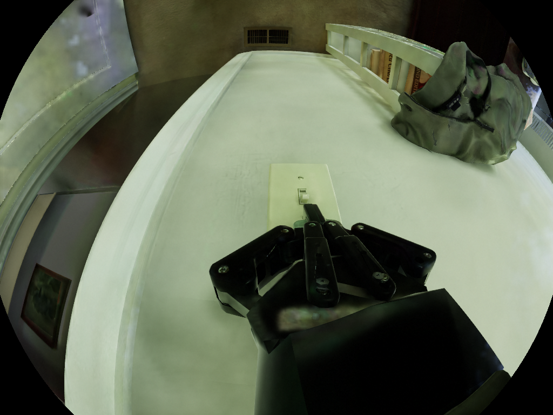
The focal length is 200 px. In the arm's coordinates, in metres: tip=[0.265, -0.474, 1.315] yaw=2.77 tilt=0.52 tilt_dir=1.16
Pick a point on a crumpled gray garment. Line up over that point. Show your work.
Crumpled gray garment: pixel (487, 124)
Spot straight below the gripper: (279, 48)
Offset right in the image ≈ 0.408 m
Offset up in the image ≈ 0.079 m (measured in the arm's xy plane; from this camera angle, the point appears below the landing spot)
Image right, in the arm's axes = (cos(yaw), sin(yaw)) = (cos(2.77), sin(2.77)) = (-0.932, 0.363)
Image up, in the arm's axes = (-sin(yaw), cos(yaw)) = (-0.363, -0.932)
Move = offset right × image right + offset up × image up = 0.408 × (-0.932, 0.363) + 0.079 × (-0.363, -0.932) = (-0.409, 0.074) m
New position = tip + move = (0.265, -0.474) + (-0.409, 0.074) = (-0.144, -0.400) m
Distance to move = √((-0.409)² + 0.074²) = 0.416 m
Already lined up (within 0.02 m)? 0.416 ≥ 0.02, so no
